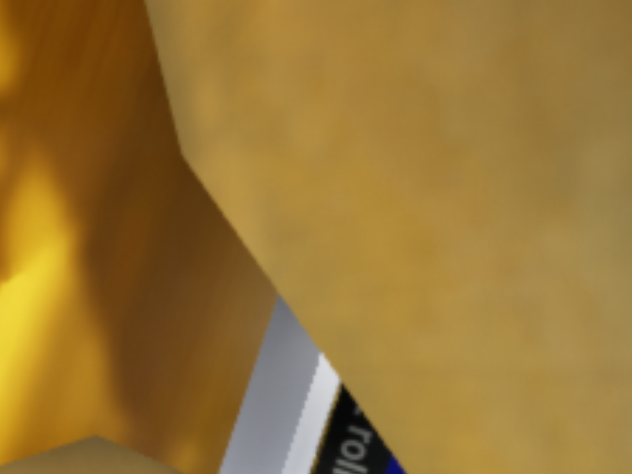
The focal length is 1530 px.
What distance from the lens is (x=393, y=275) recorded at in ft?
0.927

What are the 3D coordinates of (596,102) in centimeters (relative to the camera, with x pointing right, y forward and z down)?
(3.3, 17.8, -1.6)

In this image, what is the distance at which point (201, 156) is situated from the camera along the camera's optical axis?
0.395 metres

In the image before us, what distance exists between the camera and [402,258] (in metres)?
0.273

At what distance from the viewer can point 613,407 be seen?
213 mm

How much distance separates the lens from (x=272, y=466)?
49.8cm

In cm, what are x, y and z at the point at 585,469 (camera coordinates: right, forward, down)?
(4.1, 23.3, 3.5)

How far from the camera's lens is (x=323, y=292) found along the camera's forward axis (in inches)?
13.25

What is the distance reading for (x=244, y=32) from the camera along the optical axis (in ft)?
1.010

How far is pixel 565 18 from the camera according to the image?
0.579 feet

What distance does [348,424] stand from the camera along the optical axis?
1.972 ft
